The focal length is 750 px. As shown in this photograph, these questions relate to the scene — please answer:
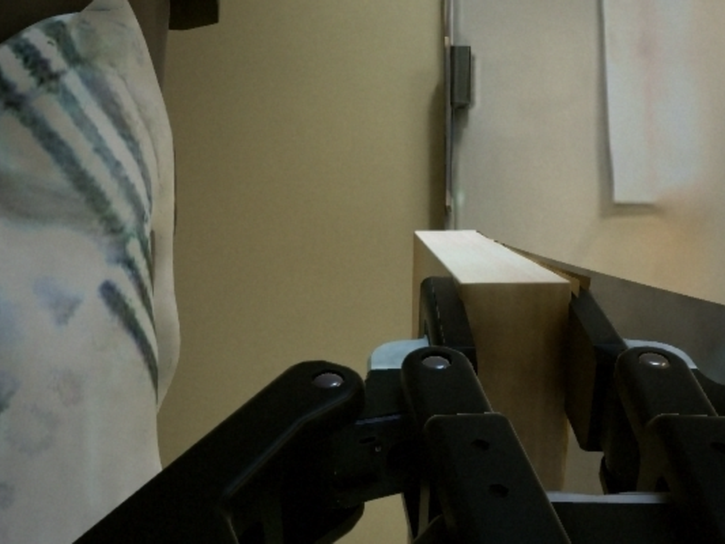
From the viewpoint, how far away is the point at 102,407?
218mm

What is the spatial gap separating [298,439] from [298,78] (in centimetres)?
139.4

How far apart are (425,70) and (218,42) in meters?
0.404

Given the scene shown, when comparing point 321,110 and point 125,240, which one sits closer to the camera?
point 125,240

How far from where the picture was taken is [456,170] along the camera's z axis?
1.388 metres

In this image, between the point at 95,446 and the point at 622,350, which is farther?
the point at 95,446

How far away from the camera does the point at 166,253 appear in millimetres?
289

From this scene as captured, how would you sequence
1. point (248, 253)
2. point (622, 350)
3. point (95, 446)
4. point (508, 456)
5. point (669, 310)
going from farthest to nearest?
point (248, 253), point (95, 446), point (669, 310), point (622, 350), point (508, 456)

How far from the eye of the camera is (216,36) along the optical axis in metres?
1.455

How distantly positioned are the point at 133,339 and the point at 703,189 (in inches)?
53.51

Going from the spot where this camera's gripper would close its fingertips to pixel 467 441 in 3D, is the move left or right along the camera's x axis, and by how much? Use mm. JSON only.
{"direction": "left", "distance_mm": 18}

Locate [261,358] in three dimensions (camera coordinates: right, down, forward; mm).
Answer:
(-180, 155, 1341)

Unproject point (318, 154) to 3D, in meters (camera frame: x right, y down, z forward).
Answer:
(-0.082, -0.222, 1.410)

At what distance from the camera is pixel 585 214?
1.372 meters

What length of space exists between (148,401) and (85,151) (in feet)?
0.270

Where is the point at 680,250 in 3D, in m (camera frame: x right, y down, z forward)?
(0.583, -0.039, 1.359)

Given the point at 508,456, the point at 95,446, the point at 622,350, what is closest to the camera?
the point at 508,456

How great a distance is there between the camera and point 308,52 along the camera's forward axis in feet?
4.752

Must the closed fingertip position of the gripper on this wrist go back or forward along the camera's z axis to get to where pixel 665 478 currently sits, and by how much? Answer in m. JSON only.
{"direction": "back", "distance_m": 0.073}

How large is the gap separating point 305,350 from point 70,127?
45.11 inches

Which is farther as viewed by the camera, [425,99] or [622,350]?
[425,99]

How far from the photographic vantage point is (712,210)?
4.503 feet

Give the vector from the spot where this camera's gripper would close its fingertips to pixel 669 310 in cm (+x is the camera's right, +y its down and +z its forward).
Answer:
(4.4, 0.0, 0.9)

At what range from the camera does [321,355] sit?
4.401ft

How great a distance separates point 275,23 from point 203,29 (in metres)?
0.140

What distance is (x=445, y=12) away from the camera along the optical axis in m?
1.440

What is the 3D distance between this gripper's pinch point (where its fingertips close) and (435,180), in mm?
1247
